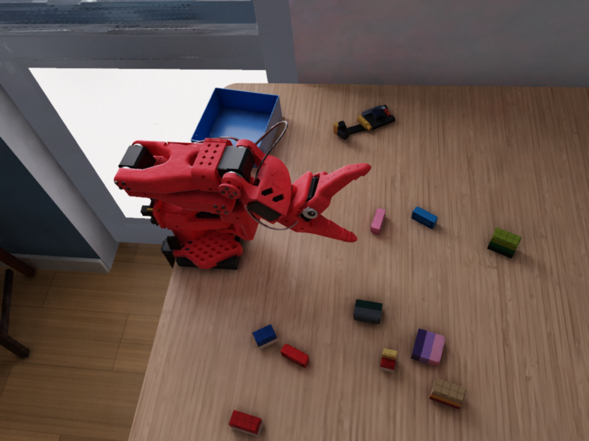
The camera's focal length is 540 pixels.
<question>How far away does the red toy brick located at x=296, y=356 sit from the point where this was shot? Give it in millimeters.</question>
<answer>About 609 mm</answer>
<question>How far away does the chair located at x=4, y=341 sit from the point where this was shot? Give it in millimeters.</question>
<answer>About 1354 mm</answer>
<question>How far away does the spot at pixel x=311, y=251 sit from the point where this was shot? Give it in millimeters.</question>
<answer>About 698 mm</answer>
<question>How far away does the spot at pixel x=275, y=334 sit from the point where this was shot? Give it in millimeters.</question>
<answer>About 642 mm</answer>
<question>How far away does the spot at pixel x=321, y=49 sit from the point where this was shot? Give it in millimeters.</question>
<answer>About 805 mm</answer>
